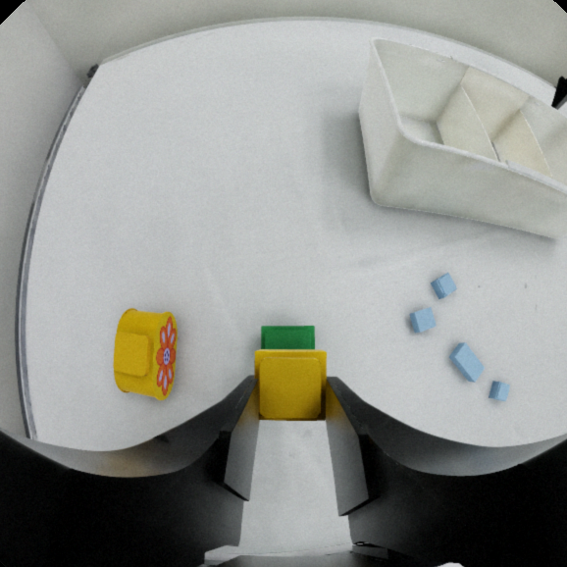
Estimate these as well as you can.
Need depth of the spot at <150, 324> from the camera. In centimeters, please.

16.3 cm

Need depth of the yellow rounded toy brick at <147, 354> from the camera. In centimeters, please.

15.3 cm

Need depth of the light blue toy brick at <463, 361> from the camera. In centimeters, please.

17.7 cm

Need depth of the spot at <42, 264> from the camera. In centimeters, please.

21.5 cm

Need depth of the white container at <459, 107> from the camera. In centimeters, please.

19.3 cm

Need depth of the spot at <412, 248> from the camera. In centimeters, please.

21.1 cm

